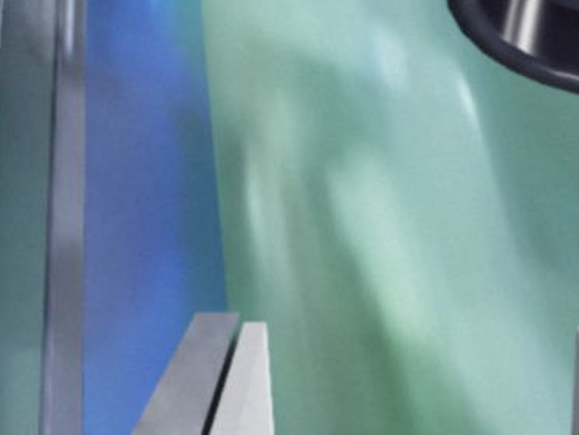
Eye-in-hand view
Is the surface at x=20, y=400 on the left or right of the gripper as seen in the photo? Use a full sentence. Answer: With respect to the fingers, the surface at x=20, y=400 is located on the left.
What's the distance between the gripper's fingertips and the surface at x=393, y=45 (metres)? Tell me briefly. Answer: The surface at x=393, y=45 sits 0.347 m from the gripper's fingertips.
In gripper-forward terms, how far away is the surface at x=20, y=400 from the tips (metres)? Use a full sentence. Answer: The along-axis distance from the fingertips to the surface at x=20, y=400 works out to 0.124 m.
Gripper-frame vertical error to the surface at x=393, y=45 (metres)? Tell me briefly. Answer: Move the gripper 0.049 m down.
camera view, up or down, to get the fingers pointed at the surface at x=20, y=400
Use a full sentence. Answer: To be aimed dead at the surface at x=20, y=400, I should move in my camera view down.
